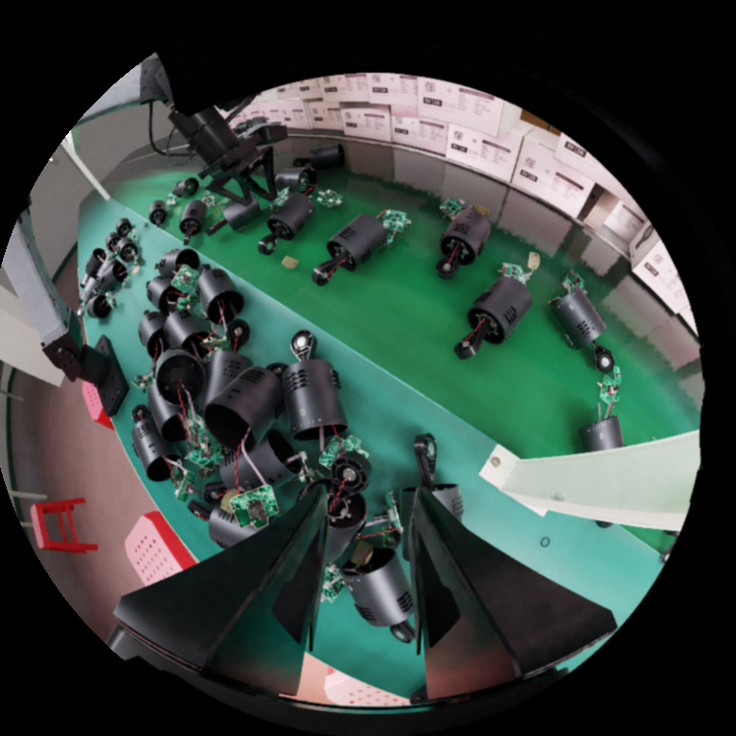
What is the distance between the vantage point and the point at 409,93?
12.35 inches

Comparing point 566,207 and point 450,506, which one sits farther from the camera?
point 566,207

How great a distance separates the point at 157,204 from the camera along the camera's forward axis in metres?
0.461

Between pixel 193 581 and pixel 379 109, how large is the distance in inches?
29.52

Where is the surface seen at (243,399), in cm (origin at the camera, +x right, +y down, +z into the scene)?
(-10.0, 2.5, 19.5)

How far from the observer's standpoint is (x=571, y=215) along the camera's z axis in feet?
1.169

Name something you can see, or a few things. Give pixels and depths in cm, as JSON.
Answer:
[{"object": "white post", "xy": [618, 472], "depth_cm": 8.6}]

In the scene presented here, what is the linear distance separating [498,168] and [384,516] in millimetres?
627

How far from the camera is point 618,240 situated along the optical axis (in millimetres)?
336

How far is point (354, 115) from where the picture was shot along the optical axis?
1.476ft

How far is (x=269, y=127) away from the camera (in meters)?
0.242

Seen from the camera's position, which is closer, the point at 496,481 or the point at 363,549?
the point at 363,549

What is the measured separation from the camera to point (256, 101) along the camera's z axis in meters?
0.553

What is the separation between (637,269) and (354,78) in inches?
28.35

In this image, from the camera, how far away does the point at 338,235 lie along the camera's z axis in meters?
0.303

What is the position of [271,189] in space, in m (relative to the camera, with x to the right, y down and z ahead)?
(-0.135, -0.251, 0.292)

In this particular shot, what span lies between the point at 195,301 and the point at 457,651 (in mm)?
432

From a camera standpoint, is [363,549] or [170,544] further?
[170,544]
